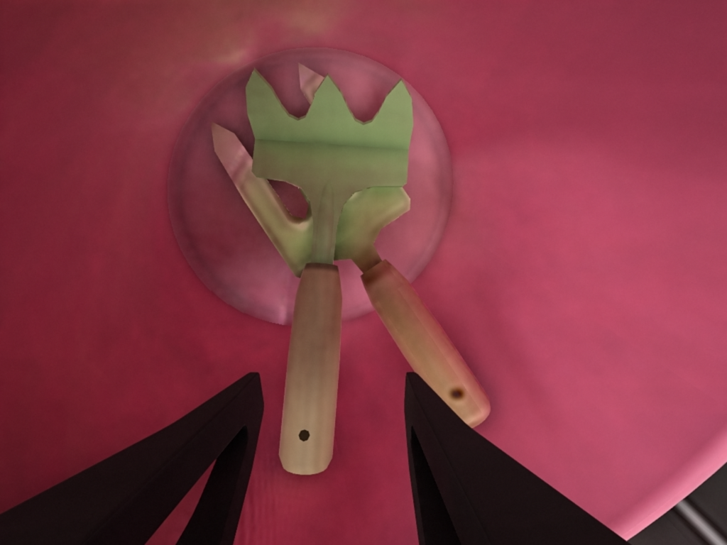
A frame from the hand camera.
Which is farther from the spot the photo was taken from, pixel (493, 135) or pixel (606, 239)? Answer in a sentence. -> Of the pair pixel (493, 135) and pixel (606, 239), the one farther out is pixel (493, 135).
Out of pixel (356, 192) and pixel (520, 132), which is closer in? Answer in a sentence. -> Of pixel (356, 192) and pixel (520, 132), nearest the camera position is pixel (520, 132).
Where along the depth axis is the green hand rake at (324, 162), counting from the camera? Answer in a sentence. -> From the lens, the green hand rake at (324, 162) is about 162 mm away.
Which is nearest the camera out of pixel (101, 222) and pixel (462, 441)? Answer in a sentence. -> Checking pixel (101, 222) against pixel (462, 441), the one with less depth is pixel (462, 441).
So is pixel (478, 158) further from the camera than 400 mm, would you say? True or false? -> false
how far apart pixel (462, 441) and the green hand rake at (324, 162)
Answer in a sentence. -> The green hand rake at (324, 162) lies at a distance from pixel (462, 441) of about 131 mm.
